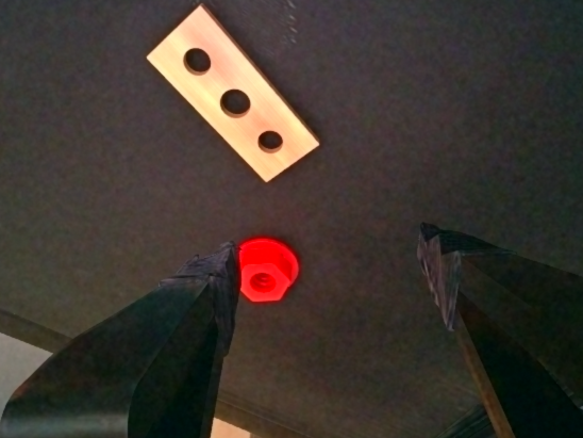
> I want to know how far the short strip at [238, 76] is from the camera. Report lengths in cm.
19.4cm from the camera.
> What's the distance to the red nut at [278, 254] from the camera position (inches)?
Depth: 9.6in.
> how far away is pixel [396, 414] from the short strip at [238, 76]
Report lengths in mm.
Around 236mm, point to point.
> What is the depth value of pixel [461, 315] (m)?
It's roughly 0.124m from the lens.
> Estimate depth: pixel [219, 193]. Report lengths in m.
I'd say 0.230m.
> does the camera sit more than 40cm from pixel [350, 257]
No
